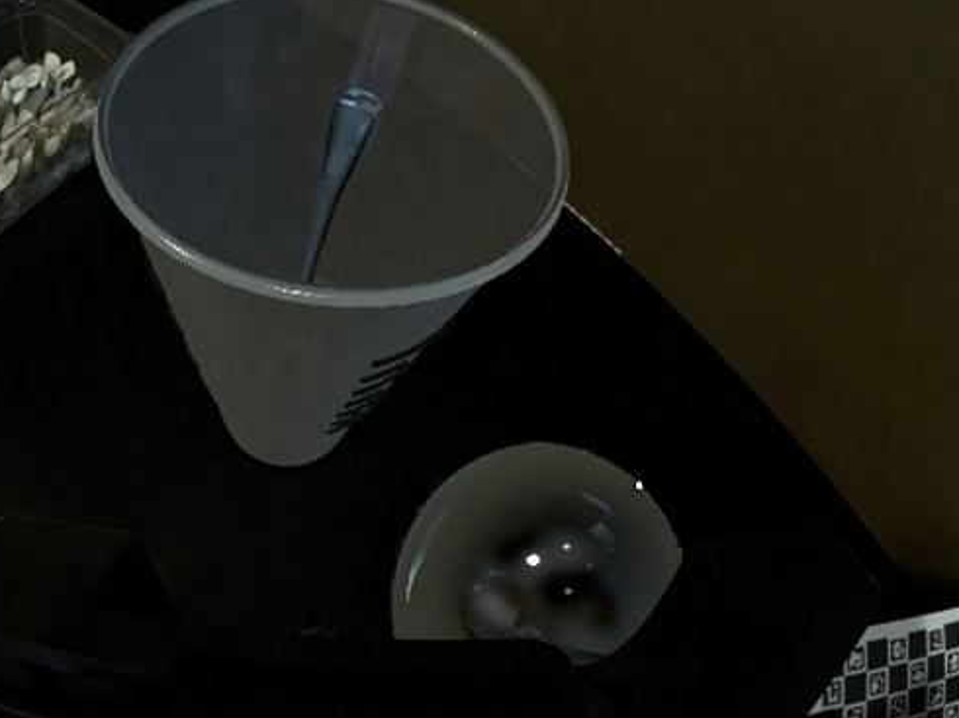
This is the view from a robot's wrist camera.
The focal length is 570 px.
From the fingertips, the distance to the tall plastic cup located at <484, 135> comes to 13.8 cm.
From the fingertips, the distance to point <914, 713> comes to 36.6 cm.
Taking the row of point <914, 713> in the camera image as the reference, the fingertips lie above it.
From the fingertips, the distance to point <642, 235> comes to 28.3 cm.
